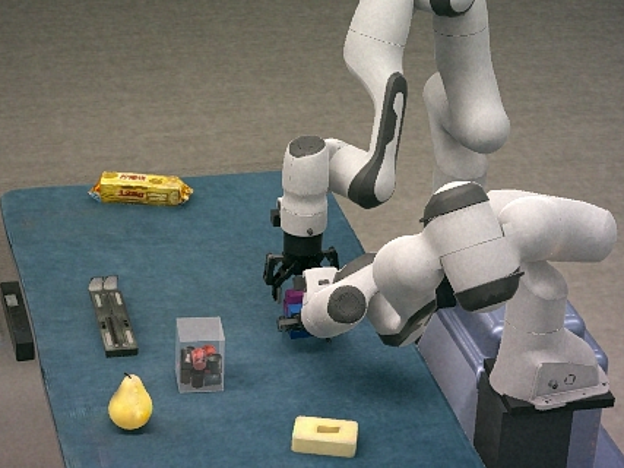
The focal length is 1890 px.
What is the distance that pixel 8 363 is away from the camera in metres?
4.983

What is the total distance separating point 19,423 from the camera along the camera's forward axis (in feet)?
15.554

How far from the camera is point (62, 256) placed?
3929 millimetres

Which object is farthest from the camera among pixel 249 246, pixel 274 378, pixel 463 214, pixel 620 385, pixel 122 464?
pixel 620 385

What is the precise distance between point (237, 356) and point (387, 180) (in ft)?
1.453

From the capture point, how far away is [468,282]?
3071 mm

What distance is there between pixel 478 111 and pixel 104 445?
1000 mm

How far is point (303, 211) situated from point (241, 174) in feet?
2.491

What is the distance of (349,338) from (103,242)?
624 millimetres

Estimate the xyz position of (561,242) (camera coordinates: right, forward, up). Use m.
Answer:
(0.428, 3.235, -0.014)

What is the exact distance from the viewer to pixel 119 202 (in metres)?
4.145

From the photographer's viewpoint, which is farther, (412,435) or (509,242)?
(412,435)

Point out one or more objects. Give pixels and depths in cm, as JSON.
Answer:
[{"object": "folding laptop stand", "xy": [120, 331], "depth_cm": 364.6}, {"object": "yellow pear", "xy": [127, 410], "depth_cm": 335.0}, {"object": "yellow sponge", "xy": [341, 436], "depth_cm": 334.0}, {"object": "clear box", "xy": [199, 363], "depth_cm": 347.1}, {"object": "yellow biscuit package", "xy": [126, 193], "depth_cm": 413.0}]

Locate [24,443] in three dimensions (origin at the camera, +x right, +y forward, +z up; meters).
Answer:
(-0.708, 4.664, -0.516)

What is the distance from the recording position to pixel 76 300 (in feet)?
12.383

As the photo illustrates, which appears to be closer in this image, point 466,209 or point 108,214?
point 466,209

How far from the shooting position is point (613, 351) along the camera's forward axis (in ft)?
16.969

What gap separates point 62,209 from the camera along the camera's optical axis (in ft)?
13.491
